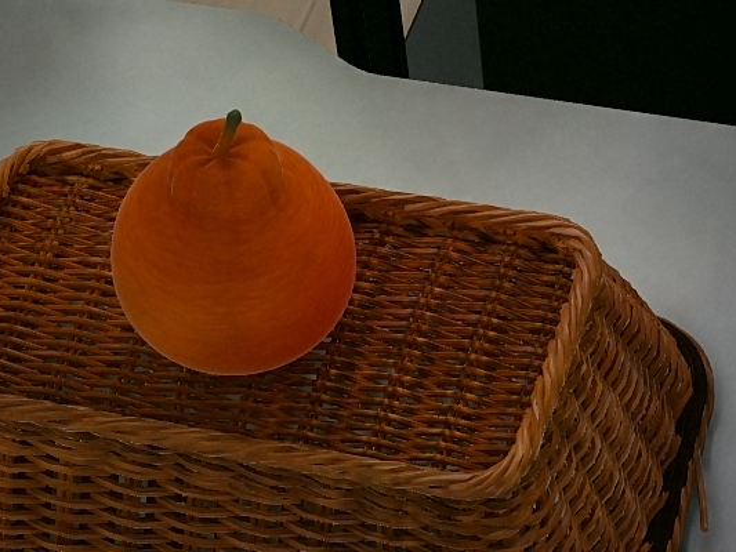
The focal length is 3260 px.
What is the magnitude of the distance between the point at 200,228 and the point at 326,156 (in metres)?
0.240

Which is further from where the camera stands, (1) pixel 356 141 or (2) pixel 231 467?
(1) pixel 356 141

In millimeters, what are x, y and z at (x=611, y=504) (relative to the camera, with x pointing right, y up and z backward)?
(86, -81, -1150)

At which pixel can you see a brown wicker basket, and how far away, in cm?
(590,360), 115.1 cm

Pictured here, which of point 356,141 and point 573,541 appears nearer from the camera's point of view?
point 573,541

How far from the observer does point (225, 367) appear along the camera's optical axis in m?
1.110

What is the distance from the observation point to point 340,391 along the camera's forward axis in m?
1.136

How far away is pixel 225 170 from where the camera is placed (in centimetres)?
108.5

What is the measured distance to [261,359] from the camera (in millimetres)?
1108

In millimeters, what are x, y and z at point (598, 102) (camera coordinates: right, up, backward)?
(130, 98, -1846)

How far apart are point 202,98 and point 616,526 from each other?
0.300m

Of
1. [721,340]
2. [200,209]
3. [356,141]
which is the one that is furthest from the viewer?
[356,141]

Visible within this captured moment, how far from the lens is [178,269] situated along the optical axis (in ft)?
3.588

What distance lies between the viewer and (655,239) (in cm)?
128.1

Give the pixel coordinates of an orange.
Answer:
(210, 276)

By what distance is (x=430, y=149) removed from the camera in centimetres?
132.2

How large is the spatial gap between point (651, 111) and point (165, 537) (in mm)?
753

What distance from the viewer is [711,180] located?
129.7cm

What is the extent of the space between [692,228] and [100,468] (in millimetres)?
276
